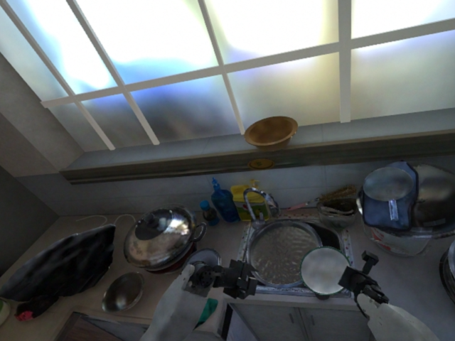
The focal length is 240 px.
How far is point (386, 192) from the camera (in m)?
0.783
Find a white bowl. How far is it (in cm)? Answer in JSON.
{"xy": [319, 273], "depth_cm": 91.8}
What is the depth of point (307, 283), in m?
0.858
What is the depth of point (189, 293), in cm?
62.5
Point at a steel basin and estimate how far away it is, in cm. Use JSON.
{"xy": [428, 213], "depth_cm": 72.3}
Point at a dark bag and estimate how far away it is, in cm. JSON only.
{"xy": [40, 277], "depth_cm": 115.4}
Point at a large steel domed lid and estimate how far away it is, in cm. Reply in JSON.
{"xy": [156, 239], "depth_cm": 100.2}
